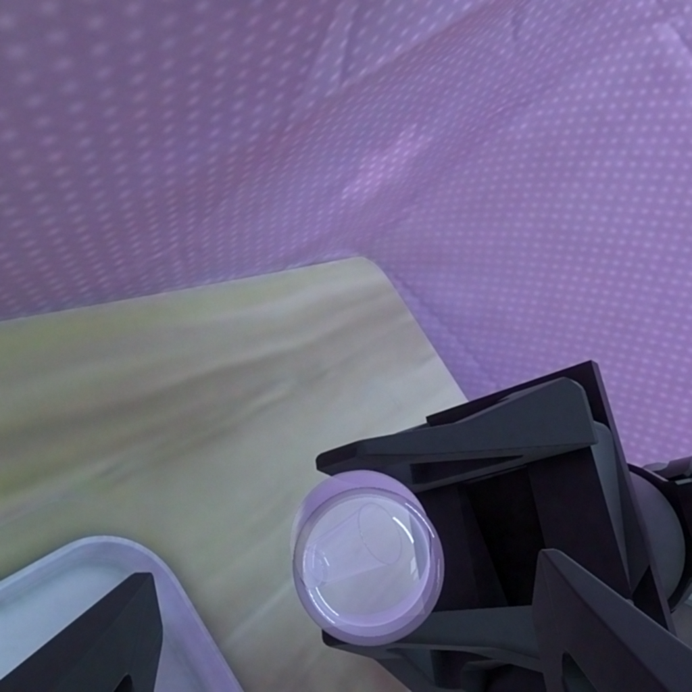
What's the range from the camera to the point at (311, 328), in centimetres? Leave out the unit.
50.9

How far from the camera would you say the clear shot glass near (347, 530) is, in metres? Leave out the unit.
0.106

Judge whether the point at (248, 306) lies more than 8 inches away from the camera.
Yes.

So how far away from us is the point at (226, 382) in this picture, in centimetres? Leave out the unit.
40.4

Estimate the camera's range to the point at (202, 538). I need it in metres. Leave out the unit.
0.330

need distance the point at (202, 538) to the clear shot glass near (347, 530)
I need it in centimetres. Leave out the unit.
24.4

